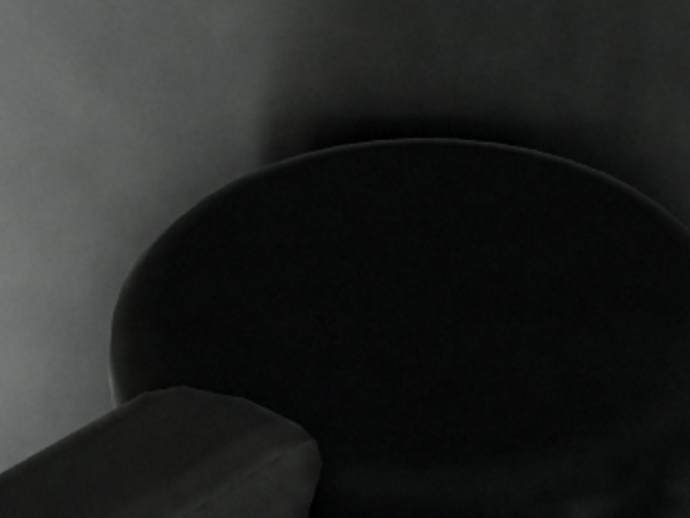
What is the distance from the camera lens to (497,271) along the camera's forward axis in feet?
0.288

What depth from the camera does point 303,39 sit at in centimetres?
10.2

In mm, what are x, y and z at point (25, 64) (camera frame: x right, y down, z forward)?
(-23, -14, 103)

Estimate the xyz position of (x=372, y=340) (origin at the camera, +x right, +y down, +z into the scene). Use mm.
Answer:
(2, 5, 82)

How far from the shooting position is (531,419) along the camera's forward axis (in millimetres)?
76

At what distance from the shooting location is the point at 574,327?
8.3 centimetres

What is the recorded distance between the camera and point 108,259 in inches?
4.44

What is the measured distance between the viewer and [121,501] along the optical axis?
7.0 centimetres

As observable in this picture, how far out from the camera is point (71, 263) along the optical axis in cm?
11.3

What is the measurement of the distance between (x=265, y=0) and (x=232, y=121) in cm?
1.0

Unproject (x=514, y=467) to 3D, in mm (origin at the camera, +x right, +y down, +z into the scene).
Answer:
(9, 11, 74)

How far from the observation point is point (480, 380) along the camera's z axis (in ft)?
0.259

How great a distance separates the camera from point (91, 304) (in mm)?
115
